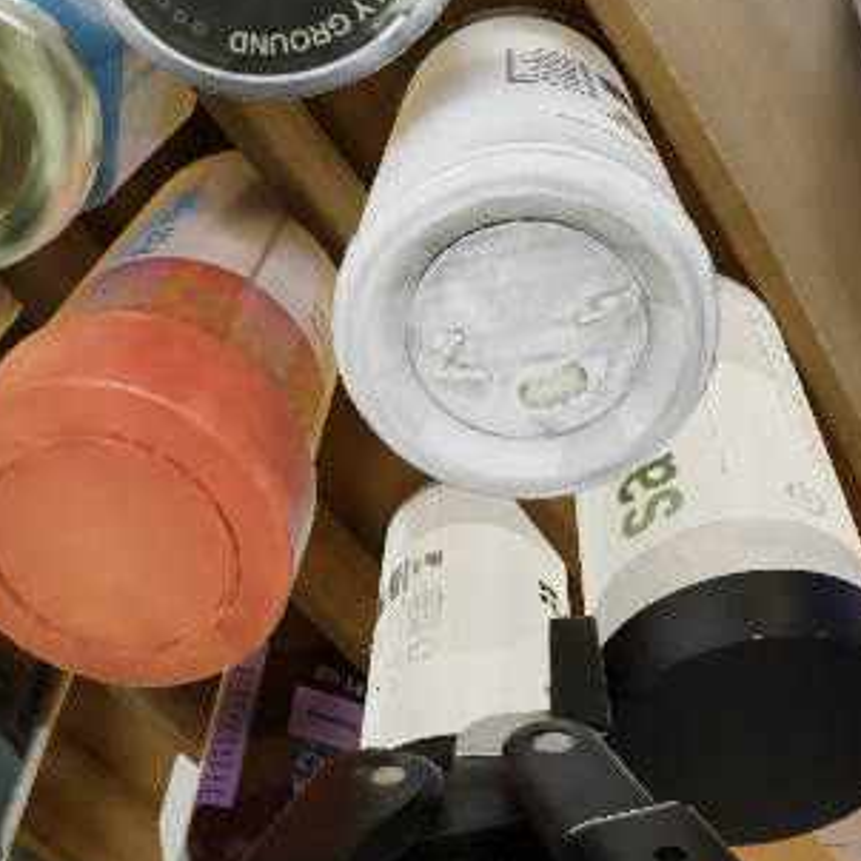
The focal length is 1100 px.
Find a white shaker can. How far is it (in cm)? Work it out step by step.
Pixel: (488, 354)
Edge pixels: (367, 204), (724, 321)
Size in pixels = sqrt((724 - 367)^2 + (321 - 204)^2) = 376 px
Physical size: about 4.6 cm
Distance from the camera = focal length * physical size / size in pixels = 1100 * 4.6 / 376 = 13.5 cm
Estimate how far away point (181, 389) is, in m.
0.138
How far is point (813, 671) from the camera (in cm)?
14.2
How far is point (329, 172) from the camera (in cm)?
21.4
